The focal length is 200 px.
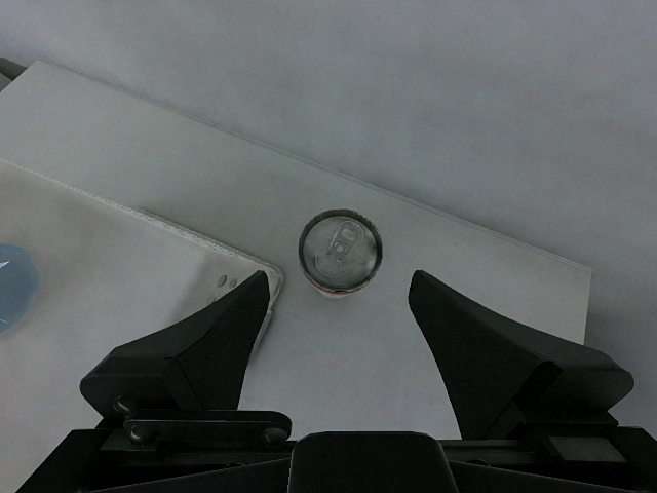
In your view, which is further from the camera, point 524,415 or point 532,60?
point 532,60

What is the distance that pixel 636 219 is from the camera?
0.182 metres

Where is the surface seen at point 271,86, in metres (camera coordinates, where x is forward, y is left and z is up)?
(0.220, 0.063, 0.176)

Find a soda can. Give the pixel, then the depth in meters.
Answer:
[326, 253], 0.129 meters

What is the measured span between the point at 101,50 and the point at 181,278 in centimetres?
41.5

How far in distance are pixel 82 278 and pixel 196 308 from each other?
71 millimetres

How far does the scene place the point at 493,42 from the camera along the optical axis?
123 millimetres

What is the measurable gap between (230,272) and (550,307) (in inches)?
14.92

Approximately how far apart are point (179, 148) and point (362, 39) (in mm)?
324

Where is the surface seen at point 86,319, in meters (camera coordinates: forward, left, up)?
(0.121, 0.146, -0.044)

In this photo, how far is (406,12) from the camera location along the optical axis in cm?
12.7

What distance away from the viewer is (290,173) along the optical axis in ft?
1.028

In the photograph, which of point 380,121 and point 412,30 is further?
point 380,121

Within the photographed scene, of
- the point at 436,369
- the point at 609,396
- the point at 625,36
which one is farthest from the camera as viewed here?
the point at 436,369

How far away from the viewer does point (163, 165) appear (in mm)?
320

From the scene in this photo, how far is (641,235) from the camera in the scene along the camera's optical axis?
195 millimetres

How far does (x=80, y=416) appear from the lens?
0.108 metres

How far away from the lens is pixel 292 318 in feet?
0.841
